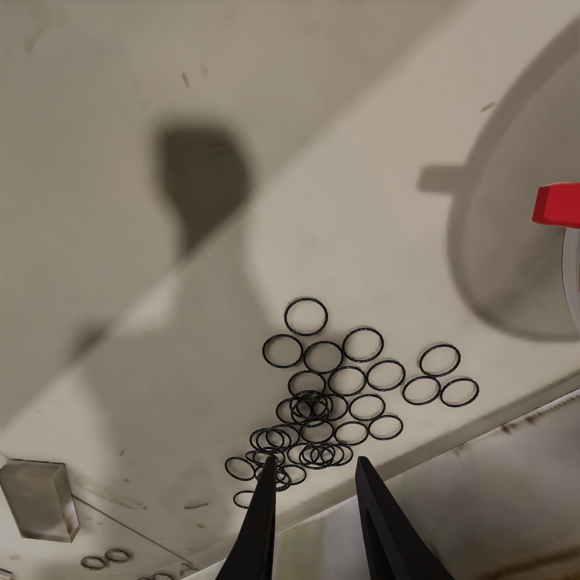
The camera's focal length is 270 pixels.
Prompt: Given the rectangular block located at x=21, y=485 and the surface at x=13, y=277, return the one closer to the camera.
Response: surface at x=13, y=277

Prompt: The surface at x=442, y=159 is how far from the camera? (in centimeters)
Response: 9.2

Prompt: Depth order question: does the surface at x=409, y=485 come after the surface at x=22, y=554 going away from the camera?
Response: no

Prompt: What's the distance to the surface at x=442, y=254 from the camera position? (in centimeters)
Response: 10.6

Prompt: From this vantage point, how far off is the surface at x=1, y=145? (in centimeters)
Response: 8.9

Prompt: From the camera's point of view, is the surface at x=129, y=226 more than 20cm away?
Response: no

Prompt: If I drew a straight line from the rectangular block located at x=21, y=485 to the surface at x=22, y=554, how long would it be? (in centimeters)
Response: 11.3

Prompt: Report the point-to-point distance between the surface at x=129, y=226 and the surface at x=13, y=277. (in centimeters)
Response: 5.7

